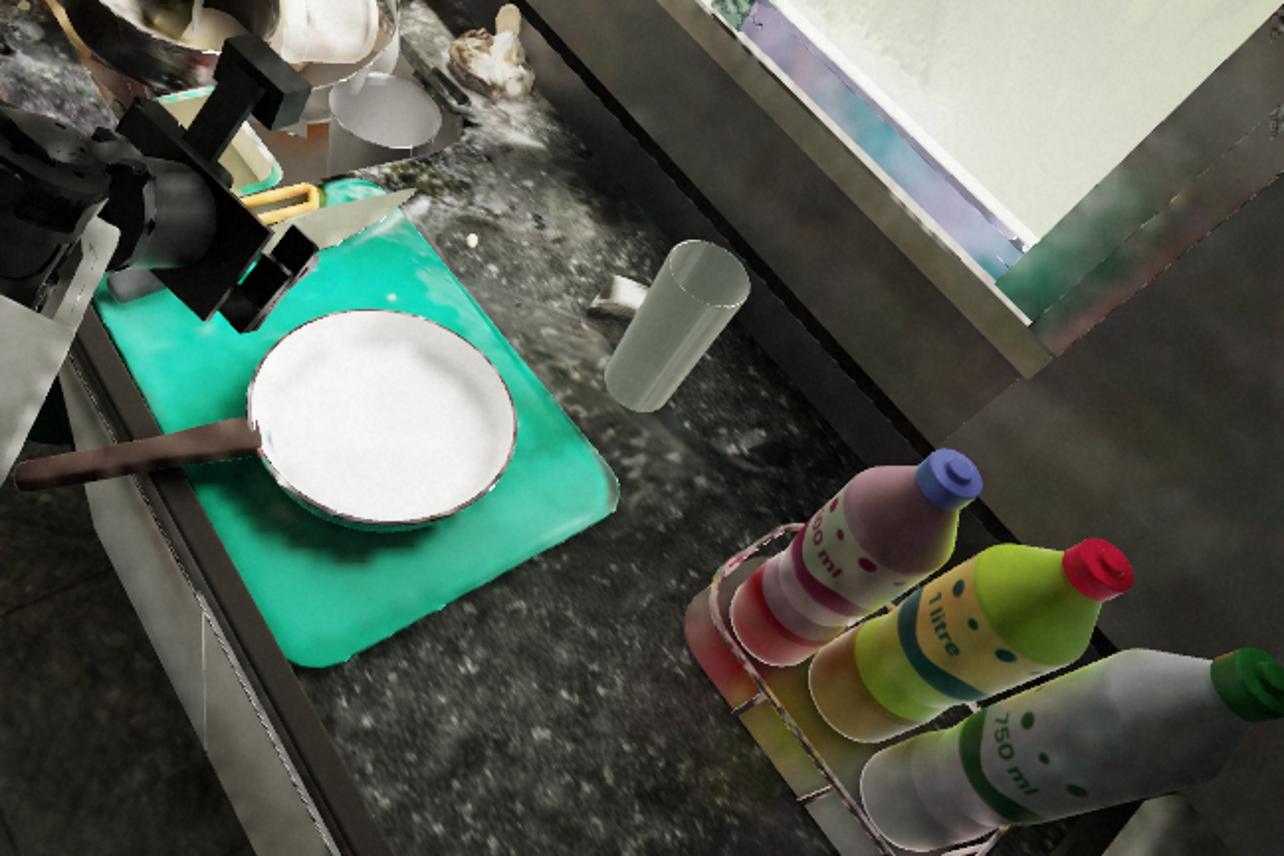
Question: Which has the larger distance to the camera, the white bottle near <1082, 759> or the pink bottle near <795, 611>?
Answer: The pink bottle.

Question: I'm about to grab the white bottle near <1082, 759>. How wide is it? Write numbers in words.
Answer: Seventy-one millimetres.

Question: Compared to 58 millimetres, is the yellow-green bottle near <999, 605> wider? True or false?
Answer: True.

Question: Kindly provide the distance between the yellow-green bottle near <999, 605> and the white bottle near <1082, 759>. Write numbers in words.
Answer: Eighty-six millimetres.

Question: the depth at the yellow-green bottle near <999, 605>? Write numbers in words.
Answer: Five hundred thirteen millimetres.

